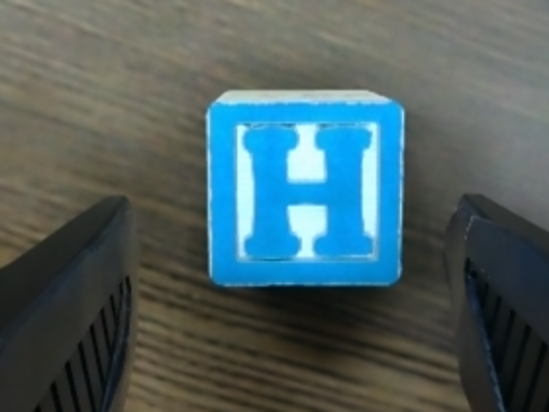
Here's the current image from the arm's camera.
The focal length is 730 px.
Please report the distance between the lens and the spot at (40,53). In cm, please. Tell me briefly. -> Estimated at 13.7 cm.
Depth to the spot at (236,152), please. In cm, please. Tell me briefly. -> Roughly 11.2 cm.
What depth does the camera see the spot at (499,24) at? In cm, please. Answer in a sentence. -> Its depth is about 13.6 cm.
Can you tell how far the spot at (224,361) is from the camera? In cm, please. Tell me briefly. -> About 15.0 cm.
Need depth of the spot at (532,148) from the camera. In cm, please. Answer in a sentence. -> It's about 14.2 cm away.
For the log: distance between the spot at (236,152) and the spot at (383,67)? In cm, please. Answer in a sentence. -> The distance is about 4.2 cm.
